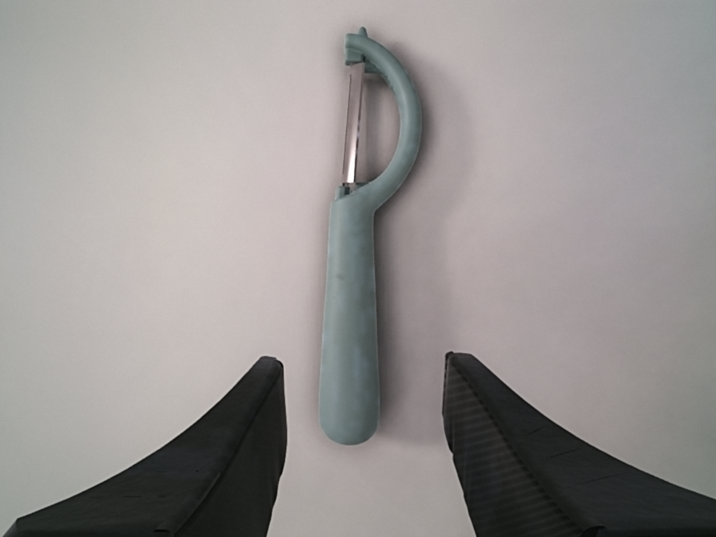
The teal peeler seen at <352, 212> sits 19.0 cm from the camera.
The photo places the point at <617, 210> at a depth of 20.4 cm.
In camera coordinates, the point at <583, 249> has a depth of 20.5 cm.
The camera sees the point at <702, 369> at a depth of 20.4 cm.
The point at <710, 292> is at a depth of 20.4 cm.
The distance from the camera to the point at <66, 295> is 21.4 cm.
distance from the teal peeler seen at <352, 212> to the point at <617, 210> is roughly 11.1 cm
